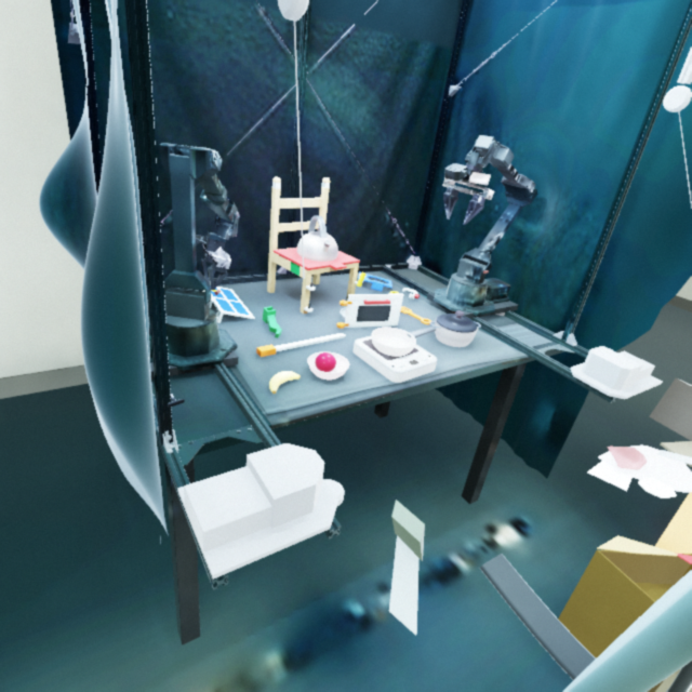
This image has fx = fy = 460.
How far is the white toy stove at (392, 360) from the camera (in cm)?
117.9
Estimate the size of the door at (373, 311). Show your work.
Actual size: about 19.2 cm
Opposite edges: (339, 311), (399, 311)
Size in the image = 399 - 339 = 60 px
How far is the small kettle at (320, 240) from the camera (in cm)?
137.0
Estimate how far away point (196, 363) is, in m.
1.02
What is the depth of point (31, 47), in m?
1.58
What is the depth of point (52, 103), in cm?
168.1
